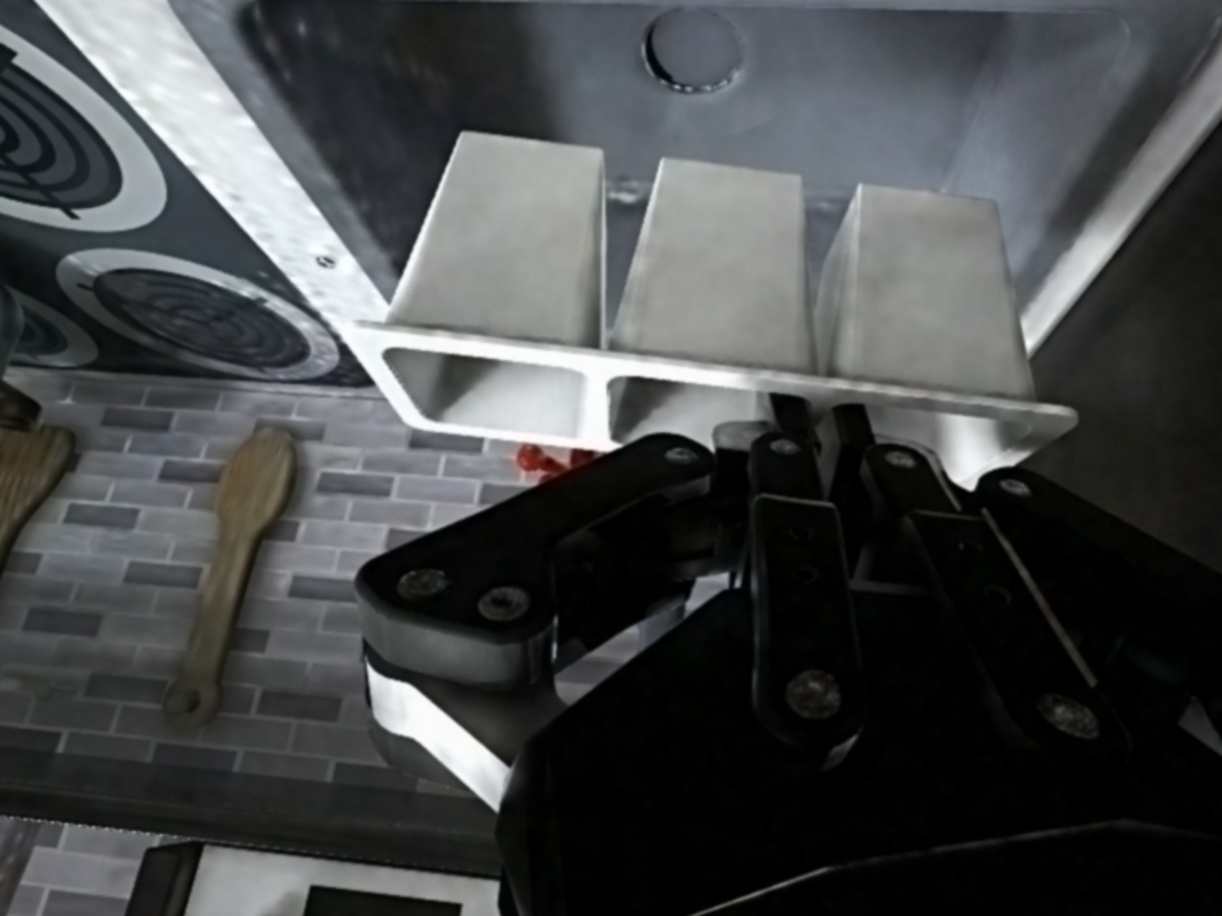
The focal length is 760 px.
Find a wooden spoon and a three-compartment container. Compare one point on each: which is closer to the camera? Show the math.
Wooden spoon: pixel (257, 490), depth ≈ 40.4 cm
Three-compartment container: pixel (907, 282), depth ≈ 15.4 cm
Comparison: 15.4 < 40.4
Answer: three-compartment container
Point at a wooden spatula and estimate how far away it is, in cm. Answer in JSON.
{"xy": [26, 479], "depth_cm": 41.5}
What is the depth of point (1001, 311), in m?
0.153
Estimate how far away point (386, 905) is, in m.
0.232
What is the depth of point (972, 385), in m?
0.145
